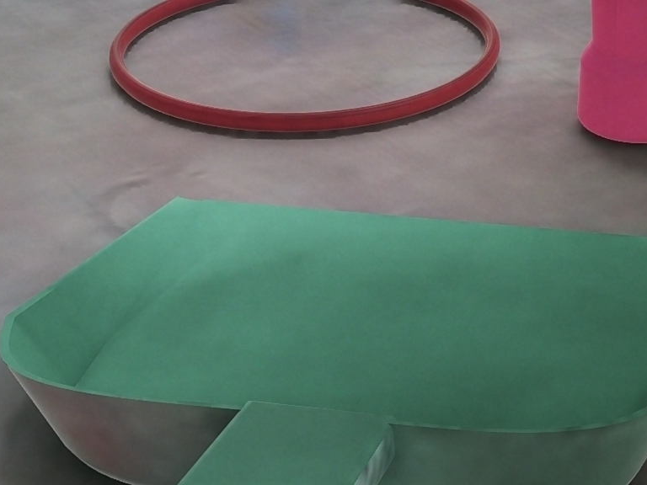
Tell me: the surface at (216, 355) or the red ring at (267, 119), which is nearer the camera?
The surface at (216, 355).
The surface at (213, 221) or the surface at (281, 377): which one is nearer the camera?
Looks like the surface at (281, 377).
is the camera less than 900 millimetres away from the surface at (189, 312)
Yes
